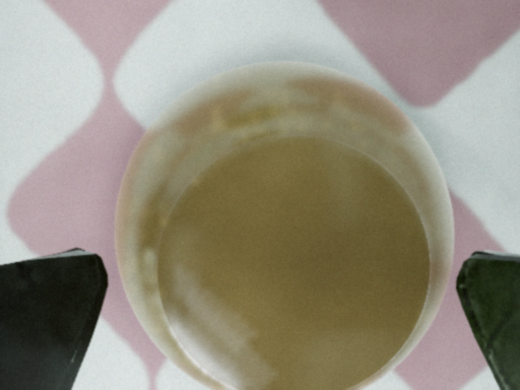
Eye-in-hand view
What is the lateral distance, with direction, from the gripper tips to the spot at (303, 149)? Tell me briefly.
Answer: About 0.6 cm right, I think.
Is the spot at (317, 118) less than 7 cm from where the fingers end? Write 1 for yes and 0 for no.
Answer: 1
If the end effector travels 2.6 cm straight along where it's pointed, does it stop short of the spot at (303, 149)? Write 1 for yes and 0 for no.
Answer: 0
What forward advance puts the fingertips level with the brown bowl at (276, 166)? Tell me briefly.
Answer: Approx. 1.2 cm.
How much approach distance remains between the fingertips and the spot at (286, 214)? Tell me briefly.
Answer: 0.6 cm forward.
how far sideways is the spot at (286, 214) from the tool tip
Tell me briefly.
Answer: Looks like 0.2 cm right.
